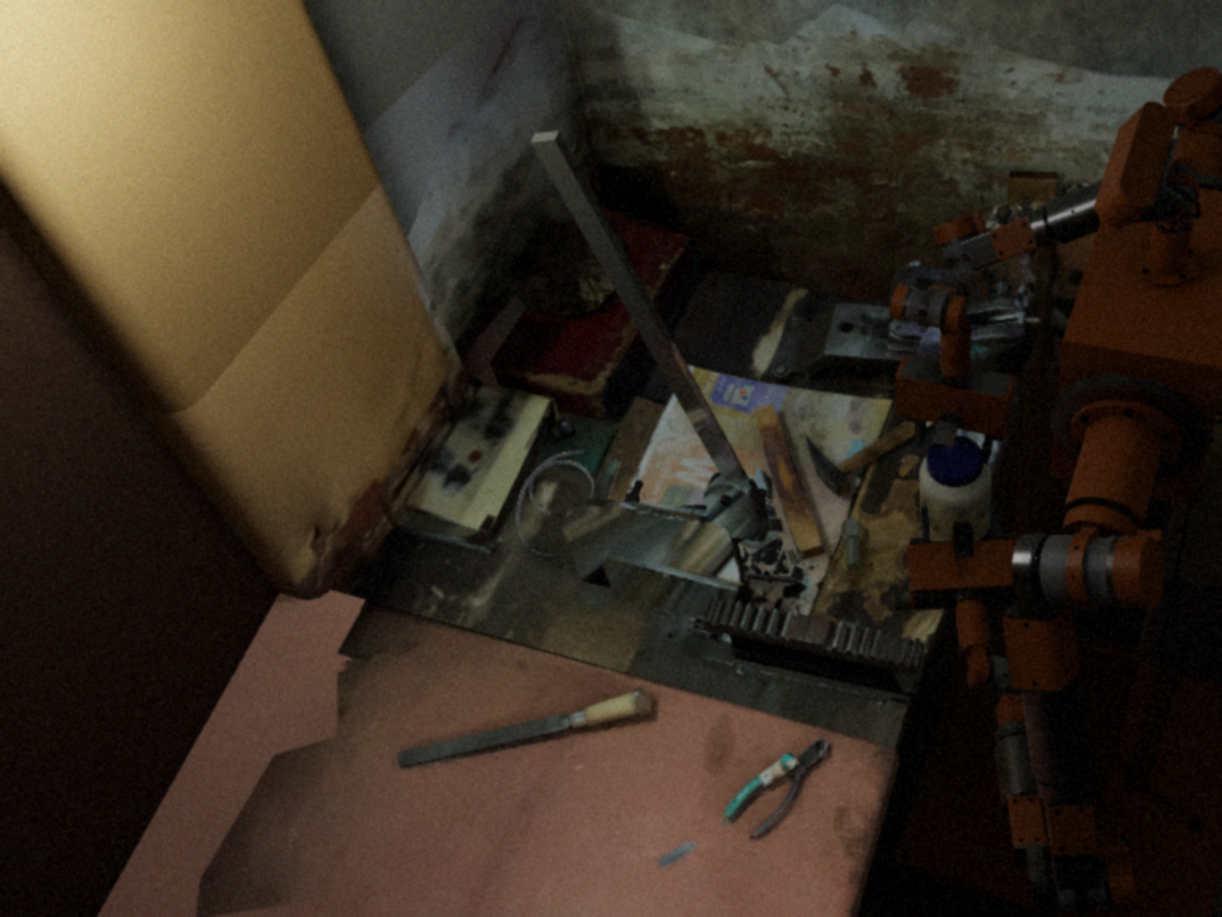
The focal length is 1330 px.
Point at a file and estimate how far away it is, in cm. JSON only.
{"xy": [607, 712], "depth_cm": 197.9}
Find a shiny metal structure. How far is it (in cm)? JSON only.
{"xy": [610, 545], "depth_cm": 208.0}
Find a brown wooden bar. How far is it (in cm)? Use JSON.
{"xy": [788, 497], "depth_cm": 219.7}
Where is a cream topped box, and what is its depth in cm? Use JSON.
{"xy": [503, 430], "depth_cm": 238.8}
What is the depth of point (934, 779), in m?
2.669
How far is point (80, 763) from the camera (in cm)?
188.9
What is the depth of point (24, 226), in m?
1.585
